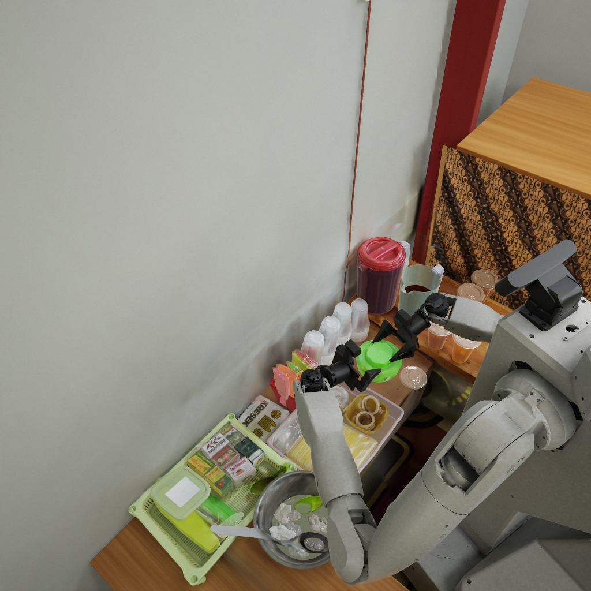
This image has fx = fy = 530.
For this image, determine the depth of the red-lidded pitcher seen at (371, 288).
a) 4.0 m
b) 0.9 m
c) 0.4 m
d) 1.9 m

d

I need to know which of the tea packet seen at (219, 476) and the surface at (582, 79) is farther from the camera.
a) the surface at (582, 79)
b) the tea packet seen at (219, 476)

a

How far is the light green basket seen at (190, 570) from where the picture was taken?
a) 1.4 m
b) 2.6 m
c) 0.8 m

a

Now find how far the red-lidded pitcher seen at (371, 288) is from the surface at (318, 389).
a) 1.1 m
b) 2.2 m
c) 0.3 m
d) 0.6 m

d

Could you work out the distance between the light green basket seen at (190, 570) and the metal scoop seen at (246, 531)?
a) 0.2 m
b) 0.1 m

a

Find the distance between the metal scoop seen at (246, 531) and the camera.
a) 1.4 m
b) 0.7 m

a

